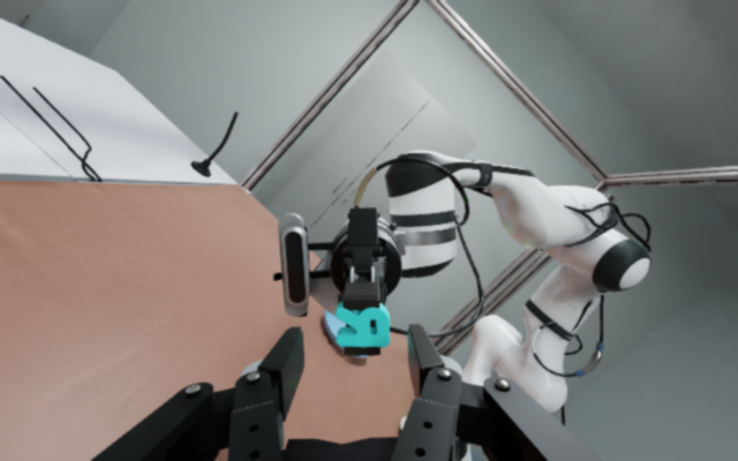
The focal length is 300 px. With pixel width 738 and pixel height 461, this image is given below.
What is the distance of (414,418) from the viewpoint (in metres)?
0.084

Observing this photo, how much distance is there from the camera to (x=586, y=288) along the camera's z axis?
63.6 centimetres

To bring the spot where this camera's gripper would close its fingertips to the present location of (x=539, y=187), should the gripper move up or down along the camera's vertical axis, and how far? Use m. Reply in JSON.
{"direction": "up", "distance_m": 0.128}

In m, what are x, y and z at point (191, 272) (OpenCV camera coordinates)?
(-0.395, 0.094, 0.680)

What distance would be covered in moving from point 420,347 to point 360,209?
151 mm

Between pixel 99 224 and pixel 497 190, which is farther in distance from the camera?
pixel 99 224

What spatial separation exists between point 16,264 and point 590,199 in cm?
87.2

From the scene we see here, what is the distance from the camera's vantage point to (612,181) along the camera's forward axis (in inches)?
50.28

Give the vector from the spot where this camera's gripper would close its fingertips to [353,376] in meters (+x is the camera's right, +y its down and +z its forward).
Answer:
(-0.037, 0.350, 0.693)

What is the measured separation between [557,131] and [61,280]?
5.278 feet

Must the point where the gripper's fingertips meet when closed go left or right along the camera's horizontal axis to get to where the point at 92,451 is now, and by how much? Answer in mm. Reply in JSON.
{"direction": "left", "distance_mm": 293}

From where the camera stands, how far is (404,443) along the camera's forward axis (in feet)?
0.249

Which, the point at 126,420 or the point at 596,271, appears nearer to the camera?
the point at 126,420

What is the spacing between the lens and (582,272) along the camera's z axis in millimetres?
590

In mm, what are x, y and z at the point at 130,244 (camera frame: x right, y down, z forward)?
(-474, 29, 606)

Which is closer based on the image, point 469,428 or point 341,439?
point 469,428

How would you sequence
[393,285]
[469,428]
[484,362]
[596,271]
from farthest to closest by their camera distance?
[484,362] → [596,271] → [393,285] → [469,428]

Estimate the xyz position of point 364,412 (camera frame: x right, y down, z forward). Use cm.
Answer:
(-1.0, 45.5, 76.2)

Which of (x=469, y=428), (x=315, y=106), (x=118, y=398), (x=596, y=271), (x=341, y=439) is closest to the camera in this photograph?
(x=469, y=428)

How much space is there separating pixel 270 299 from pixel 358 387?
33.9cm

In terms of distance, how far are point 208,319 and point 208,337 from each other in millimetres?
44

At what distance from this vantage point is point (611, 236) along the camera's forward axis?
561 mm

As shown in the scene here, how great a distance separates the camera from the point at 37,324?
383 mm

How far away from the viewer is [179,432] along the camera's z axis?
0.091m

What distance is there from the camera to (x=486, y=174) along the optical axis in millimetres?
455

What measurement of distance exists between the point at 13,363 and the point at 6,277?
13.2cm

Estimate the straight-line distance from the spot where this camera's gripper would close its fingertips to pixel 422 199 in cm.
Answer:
28.5
